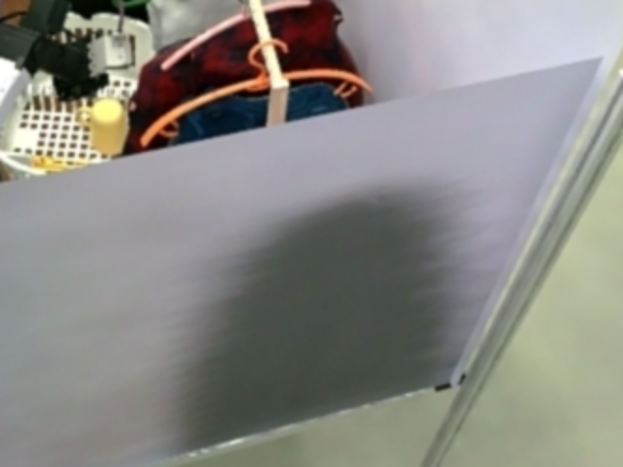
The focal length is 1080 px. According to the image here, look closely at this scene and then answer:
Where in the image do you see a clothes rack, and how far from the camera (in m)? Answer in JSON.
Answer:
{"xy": [274, 119], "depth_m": 1.617}

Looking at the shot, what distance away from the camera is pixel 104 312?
1.361 metres

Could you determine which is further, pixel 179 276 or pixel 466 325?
pixel 466 325

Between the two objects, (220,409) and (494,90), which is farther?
(220,409)

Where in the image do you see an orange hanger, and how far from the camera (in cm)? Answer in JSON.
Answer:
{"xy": [154, 130], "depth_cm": 168.9}

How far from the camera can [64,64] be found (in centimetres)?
173.8

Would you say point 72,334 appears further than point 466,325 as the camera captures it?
No

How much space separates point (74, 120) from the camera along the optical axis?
2.220 m

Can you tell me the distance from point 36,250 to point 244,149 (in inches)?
10.26

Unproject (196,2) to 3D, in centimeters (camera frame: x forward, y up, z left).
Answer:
(193.7, 42.0, 21.0)

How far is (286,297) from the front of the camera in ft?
4.880

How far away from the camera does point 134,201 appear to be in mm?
1167

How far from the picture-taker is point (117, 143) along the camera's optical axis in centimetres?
216.1

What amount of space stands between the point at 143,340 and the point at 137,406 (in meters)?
0.223

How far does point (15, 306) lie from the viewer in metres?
1.280

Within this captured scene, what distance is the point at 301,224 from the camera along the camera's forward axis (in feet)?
4.347

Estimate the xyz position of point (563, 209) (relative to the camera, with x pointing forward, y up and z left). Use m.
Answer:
(1.396, 0.032, -0.326)

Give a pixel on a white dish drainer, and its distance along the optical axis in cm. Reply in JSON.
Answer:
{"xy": [27, 141], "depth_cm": 218.4}

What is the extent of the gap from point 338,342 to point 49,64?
2.101 feet

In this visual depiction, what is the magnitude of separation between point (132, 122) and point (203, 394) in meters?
0.460
